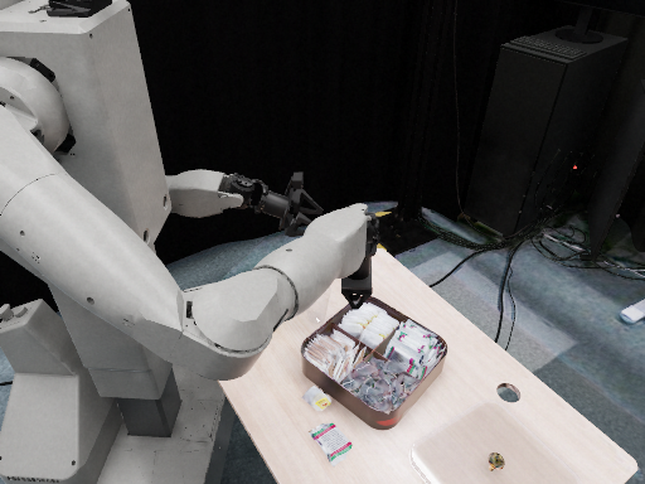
please estimate depth for the mesh tea bag seen at column 363, row 368
1.042 m
nearer the camera? the brown tea box seen at column 339, row 396 or the spot at column 194, row 345
the spot at column 194, row 345
distance camera the spot at column 445, row 333
1.211 m
